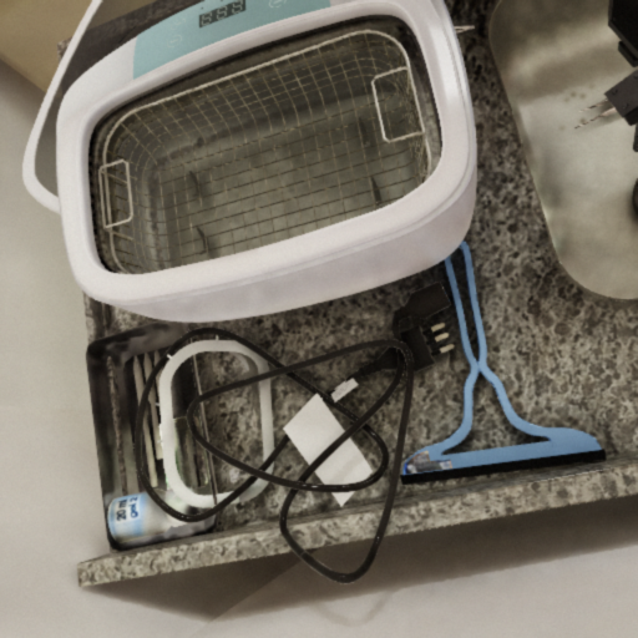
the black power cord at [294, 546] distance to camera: 408 millimeters
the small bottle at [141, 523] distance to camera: 479 millimeters
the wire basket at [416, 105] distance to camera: 368 millimeters
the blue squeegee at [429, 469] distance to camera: 460 millimeters
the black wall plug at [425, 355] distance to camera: 467 millimeters
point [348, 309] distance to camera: 513 millimeters
